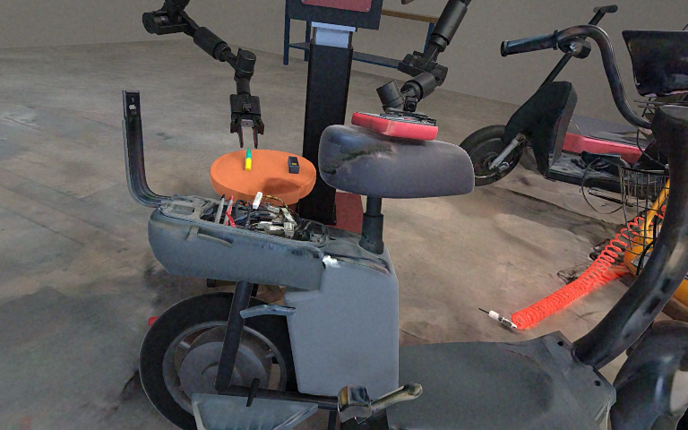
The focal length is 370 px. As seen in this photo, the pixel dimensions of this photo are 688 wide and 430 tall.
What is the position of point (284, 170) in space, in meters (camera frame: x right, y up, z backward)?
(-0.178, 0.132, -1.109)

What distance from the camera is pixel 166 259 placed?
0.664 metres

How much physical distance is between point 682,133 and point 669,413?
1.835 ft

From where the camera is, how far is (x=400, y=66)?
1.275m

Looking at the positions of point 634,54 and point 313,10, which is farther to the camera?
point 313,10

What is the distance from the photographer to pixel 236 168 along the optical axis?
3.541 feet

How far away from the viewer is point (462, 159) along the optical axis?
2.111 feet

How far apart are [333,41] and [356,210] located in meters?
0.788

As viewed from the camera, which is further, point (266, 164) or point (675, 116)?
point (266, 164)

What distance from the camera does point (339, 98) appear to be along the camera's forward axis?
1414mm

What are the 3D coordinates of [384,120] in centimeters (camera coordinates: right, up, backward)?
(6.3, 14.6, -57.7)

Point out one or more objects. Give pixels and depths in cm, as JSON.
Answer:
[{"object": "scooter seat", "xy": [389, 175], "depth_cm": 57.1}, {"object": "dark bent panel", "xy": [152, 200], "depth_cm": 70.6}]

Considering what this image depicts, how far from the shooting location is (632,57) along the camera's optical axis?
2.435 ft

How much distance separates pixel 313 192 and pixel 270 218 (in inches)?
33.61

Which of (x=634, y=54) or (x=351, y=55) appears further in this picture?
(x=351, y=55)

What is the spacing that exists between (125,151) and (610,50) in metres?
0.935

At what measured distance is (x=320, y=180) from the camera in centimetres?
158.9

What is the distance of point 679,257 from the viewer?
0.721 m
